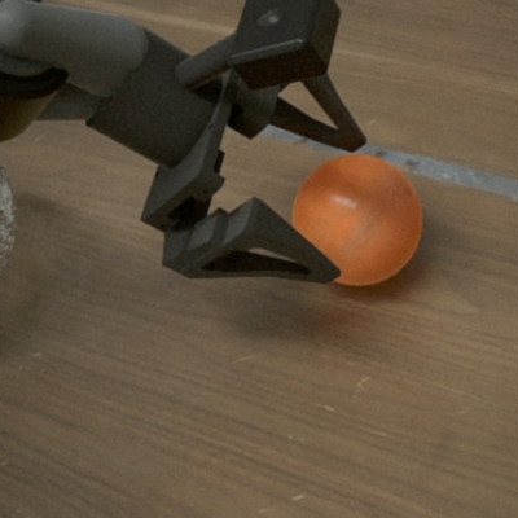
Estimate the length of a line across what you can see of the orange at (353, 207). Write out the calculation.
True span ≈ 7.4 cm
Edges: (321, 164), (400, 269)
Apparent span = √((400 − 321)² + (269 − 164)²) = 131 px
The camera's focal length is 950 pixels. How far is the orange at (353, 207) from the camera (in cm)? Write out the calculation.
Depth = focal length × true span ÷ apparent span = 950 × 7.4 ÷ 131 = 53.7 cm
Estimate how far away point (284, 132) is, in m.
0.67
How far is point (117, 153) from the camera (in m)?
0.69
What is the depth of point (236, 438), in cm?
50.3
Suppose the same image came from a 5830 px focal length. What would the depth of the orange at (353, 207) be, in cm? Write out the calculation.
Depth = focal length × true span ÷ apparent span = 5830 × 7.4 ÷ 131 = 329.3 cm
